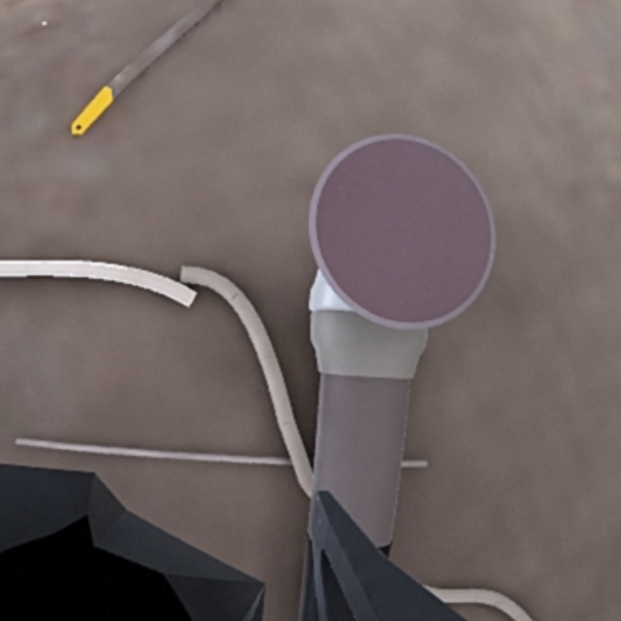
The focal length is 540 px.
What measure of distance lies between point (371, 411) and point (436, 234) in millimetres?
100

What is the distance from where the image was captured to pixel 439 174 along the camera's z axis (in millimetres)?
248

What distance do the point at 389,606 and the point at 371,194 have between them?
191 mm

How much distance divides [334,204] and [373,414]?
114mm

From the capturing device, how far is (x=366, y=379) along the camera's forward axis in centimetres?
28.4

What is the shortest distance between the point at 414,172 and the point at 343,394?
0.119m

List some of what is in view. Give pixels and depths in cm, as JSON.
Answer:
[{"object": "angle grinder", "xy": [371, 316], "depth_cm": 24.0}]

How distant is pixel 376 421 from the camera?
28.4 cm

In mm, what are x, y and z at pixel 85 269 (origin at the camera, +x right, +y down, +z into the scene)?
(-129, -25, 292)

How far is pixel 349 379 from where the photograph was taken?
0.929 ft

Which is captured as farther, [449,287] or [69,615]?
[449,287]

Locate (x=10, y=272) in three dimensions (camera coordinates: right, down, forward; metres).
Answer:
(-0.177, -0.024, 0.286)

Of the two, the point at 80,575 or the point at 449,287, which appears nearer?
the point at 80,575

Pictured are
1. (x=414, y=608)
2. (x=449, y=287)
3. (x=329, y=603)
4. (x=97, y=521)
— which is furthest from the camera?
(x=449, y=287)

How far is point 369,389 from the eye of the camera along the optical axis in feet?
0.932

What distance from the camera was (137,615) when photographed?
0.070ft

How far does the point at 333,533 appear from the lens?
0.359ft

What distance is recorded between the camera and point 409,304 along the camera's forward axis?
0.243 metres
